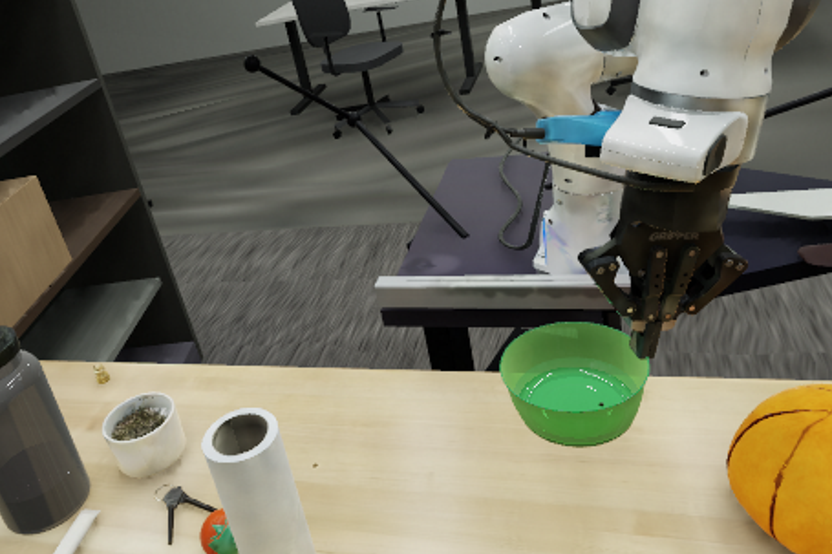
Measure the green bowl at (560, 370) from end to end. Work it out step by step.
True size: about 11.4 cm
Endpoints: (505, 384), (645, 384)
Size in the image = 645 - 505 = 140 px
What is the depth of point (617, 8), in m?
0.503
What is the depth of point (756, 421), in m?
0.554
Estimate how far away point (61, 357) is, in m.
2.193
